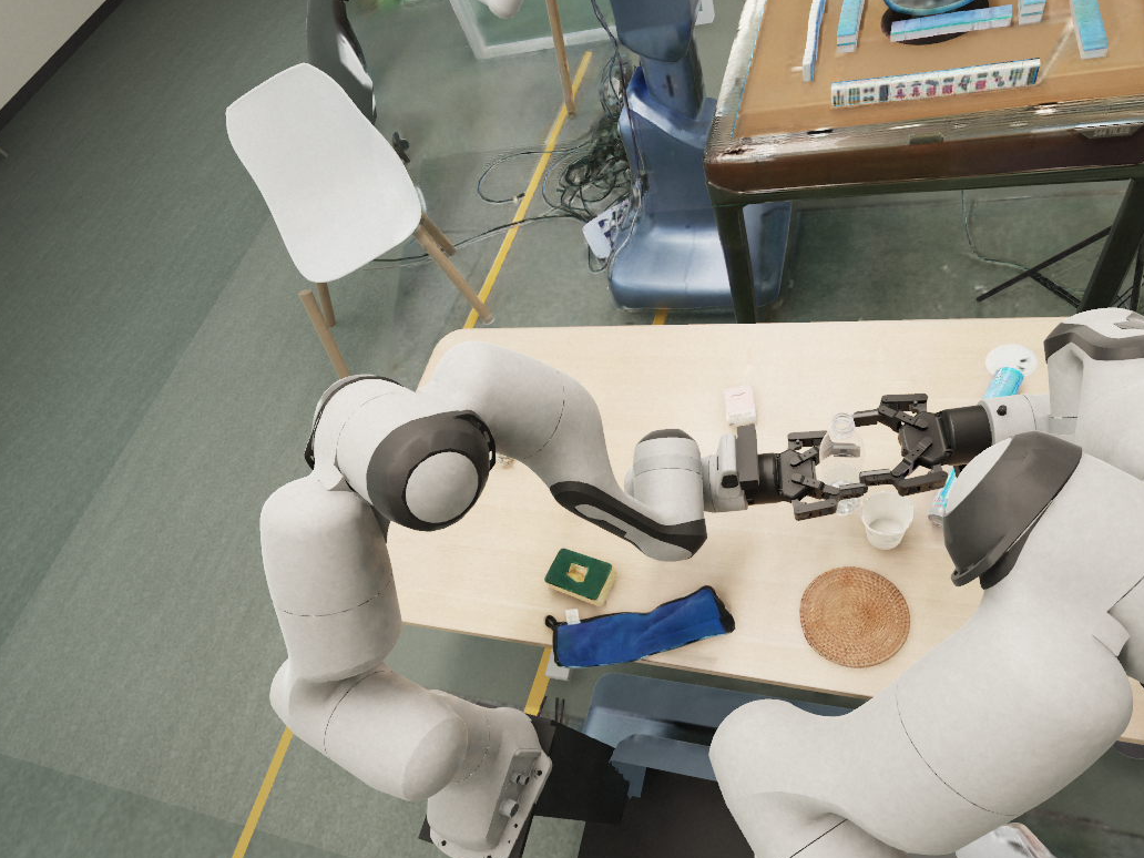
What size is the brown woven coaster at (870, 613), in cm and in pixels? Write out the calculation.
True size: about 15.7 cm
Opposite edges: (800, 617), (910, 617)
Size in the image = 910 - 800 = 110 px
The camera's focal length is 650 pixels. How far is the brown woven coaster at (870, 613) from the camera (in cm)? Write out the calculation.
Distance = focal length * true size / size in the image = 650 * 15.7 / 110 = 92.8 cm
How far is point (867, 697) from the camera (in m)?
0.928
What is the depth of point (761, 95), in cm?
157.8
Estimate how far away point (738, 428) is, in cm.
91.8
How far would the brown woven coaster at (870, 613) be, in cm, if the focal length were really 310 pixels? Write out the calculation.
Distance = focal length * true size / size in the image = 310 * 15.7 / 110 = 44.2 cm
